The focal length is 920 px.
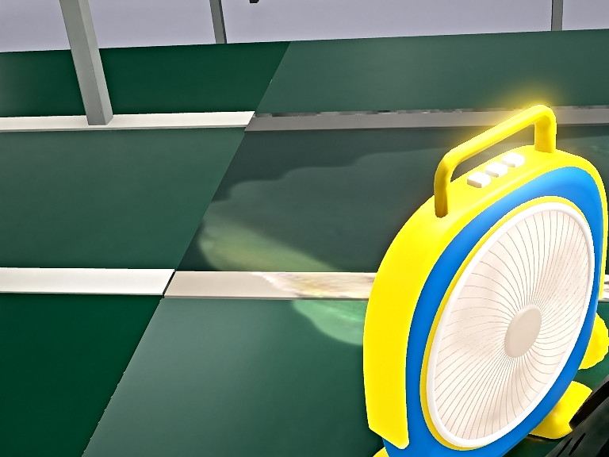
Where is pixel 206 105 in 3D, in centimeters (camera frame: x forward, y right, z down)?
(160.8, -17.1, -21.4)

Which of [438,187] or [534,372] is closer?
[438,187]

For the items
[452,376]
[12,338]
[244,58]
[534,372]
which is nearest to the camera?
[452,376]

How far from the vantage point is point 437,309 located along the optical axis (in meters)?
0.652

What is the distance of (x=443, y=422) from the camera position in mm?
704

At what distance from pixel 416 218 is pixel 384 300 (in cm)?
6.3

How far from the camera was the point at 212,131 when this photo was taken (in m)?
1.516

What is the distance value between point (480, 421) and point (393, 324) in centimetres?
14.9

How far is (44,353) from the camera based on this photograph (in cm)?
102.8

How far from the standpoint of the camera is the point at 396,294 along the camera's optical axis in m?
0.644

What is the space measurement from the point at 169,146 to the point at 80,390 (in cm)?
59.8

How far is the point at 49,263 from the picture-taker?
1.201 metres

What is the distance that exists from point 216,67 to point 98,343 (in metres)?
0.862

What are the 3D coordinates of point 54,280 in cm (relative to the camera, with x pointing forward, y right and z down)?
(115.3, -31.4, 6.5)

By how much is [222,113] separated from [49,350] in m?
0.646

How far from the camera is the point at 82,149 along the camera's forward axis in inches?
59.18

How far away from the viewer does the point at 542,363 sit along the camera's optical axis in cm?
77.1

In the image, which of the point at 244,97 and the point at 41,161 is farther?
the point at 244,97

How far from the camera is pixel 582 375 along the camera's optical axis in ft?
2.987

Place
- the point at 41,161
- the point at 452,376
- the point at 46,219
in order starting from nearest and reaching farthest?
1. the point at 452,376
2. the point at 46,219
3. the point at 41,161

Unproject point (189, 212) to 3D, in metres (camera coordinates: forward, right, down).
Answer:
(1.284, -0.161, -0.023)

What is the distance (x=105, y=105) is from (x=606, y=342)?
3.278ft
